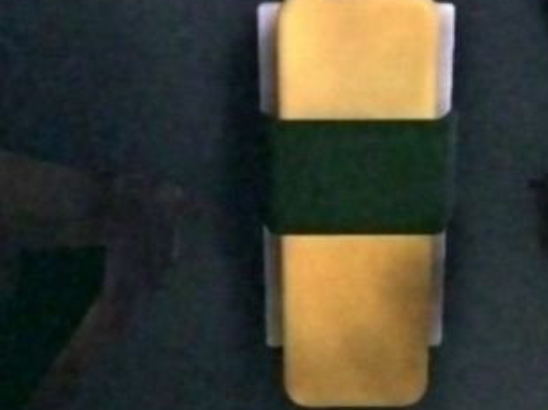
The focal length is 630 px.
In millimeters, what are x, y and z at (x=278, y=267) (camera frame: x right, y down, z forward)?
(1, 12, 128)

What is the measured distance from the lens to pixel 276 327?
0.13 meters

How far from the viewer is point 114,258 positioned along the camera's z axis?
3.68 inches

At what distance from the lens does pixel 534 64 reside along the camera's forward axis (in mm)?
131

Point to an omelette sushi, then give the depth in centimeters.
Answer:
[375, 281], 11.6 centimeters

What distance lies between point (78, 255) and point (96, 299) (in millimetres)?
12

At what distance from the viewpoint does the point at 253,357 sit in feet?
0.52

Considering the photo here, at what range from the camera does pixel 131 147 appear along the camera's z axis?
145mm

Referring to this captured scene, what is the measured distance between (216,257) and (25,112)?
0.05 m

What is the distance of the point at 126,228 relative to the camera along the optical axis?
0.315ft

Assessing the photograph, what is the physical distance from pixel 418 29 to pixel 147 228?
5.5 cm

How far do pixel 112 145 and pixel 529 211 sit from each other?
9.6 cm

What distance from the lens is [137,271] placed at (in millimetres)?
102

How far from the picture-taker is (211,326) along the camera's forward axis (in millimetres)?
157

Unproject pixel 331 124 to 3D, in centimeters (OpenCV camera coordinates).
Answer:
(1.0, -1.4, 10.6)

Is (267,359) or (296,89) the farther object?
(267,359)
